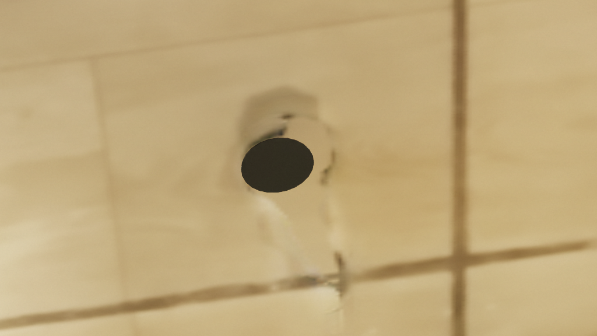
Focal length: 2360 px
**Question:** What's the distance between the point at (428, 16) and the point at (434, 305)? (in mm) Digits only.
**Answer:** 154

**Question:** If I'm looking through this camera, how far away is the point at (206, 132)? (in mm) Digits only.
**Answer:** 881

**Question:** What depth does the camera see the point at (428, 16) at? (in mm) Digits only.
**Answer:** 859

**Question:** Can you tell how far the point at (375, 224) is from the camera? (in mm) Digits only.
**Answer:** 928

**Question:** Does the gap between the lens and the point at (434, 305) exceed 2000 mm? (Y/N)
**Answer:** N

